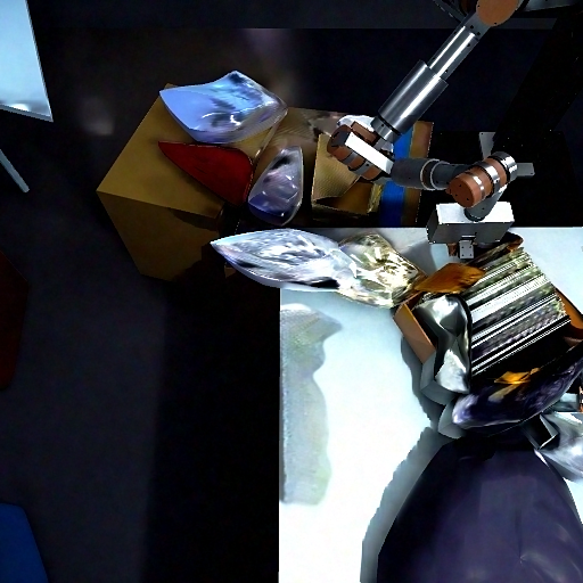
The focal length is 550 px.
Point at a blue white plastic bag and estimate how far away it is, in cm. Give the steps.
Location: (229, 96)
Edges: (177, 121), (276, 95)
Apparent span = √((276 − 177)² + (121 − 95)²) = 102 px
Real span ≈ 31.0 cm
Distance from the camera = focal length × real span / apparent span = 550 × 31.0 / 102 = 167.2 cm
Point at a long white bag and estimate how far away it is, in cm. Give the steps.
Location: (295, 270)
Edges: (217, 252), (356, 265)
Apparent span = √((356 − 217)² + (265 − 252)²) = 140 px
Real span ≈ 31.6 cm
Distance from the camera = focal length × real span / apparent span = 550 × 31.6 / 140 = 124.1 cm
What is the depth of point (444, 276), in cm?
121.1
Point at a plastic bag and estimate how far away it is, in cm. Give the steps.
Location: (276, 204)
Edges: (261, 173), (302, 193)
Apparent span = √((302 − 261)² + (193 − 173)²) = 46 px
Real span ≈ 13.3 cm
Distance from the camera = focal length × real span / apparent span = 550 × 13.3 / 46 = 159.0 cm
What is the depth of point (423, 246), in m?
1.388
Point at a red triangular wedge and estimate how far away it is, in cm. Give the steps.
Location: (235, 183)
Edges: (194, 180), (219, 145)
Apparent span = √((219 − 194)² + (180 − 145)²) = 43 px
Real span ≈ 13.2 cm
Distance from the camera = focal length × real span / apparent span = 550 × 13.2 / 43 = 168.8 cm
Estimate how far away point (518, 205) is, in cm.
188.0
